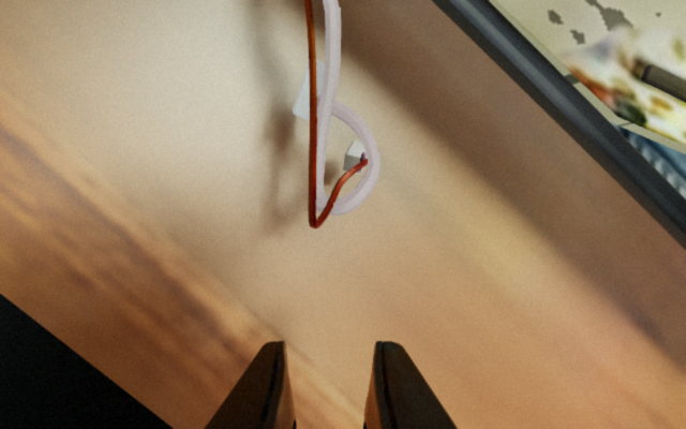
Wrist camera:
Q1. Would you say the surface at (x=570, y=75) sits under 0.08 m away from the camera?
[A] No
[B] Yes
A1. [A]

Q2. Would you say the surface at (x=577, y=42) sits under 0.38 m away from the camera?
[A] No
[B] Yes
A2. [B]

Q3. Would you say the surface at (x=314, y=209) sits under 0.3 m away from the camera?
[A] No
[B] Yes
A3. [B]

